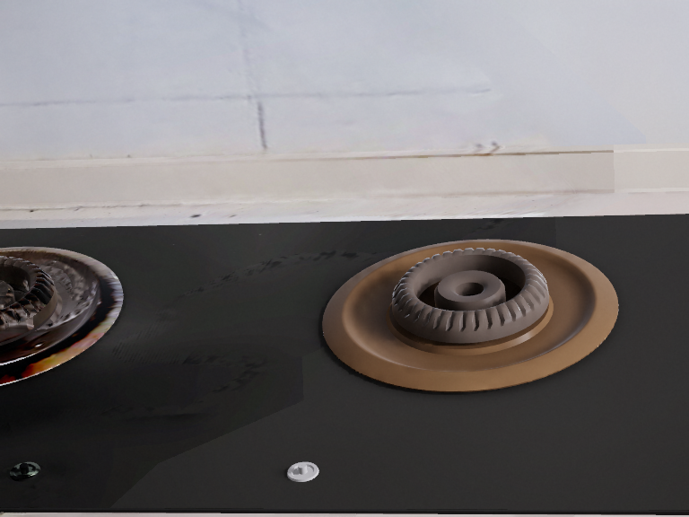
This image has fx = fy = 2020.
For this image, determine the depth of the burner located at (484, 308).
1.52 m.
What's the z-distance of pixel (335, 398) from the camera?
1.46 m.
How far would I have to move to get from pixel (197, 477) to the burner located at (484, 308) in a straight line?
0.27 m.
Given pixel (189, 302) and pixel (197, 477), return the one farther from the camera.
Pixel (189, 302).
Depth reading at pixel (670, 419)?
1.39 m.
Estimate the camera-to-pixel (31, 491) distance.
1.40 m.
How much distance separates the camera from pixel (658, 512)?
1.30 m.
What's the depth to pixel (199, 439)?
1.43 m.
